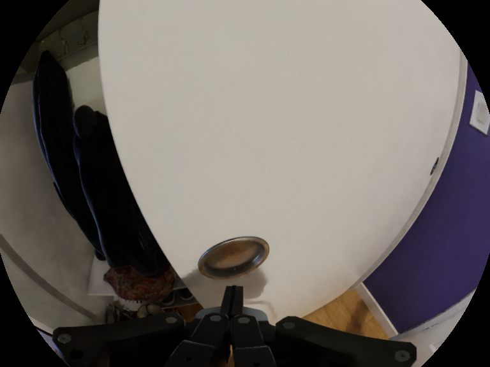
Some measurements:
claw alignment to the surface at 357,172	10.4 centimeters right; 9.0 centimeters up
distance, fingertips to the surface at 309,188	9.2 centimeters
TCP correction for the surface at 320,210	7.1 centimeters right; 5.9 centimeters up
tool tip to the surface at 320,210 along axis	3.0 centimeters
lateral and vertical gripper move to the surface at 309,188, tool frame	5.2 centimeters right; 7.5 centimeters up
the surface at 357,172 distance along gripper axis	1.7 centimeters
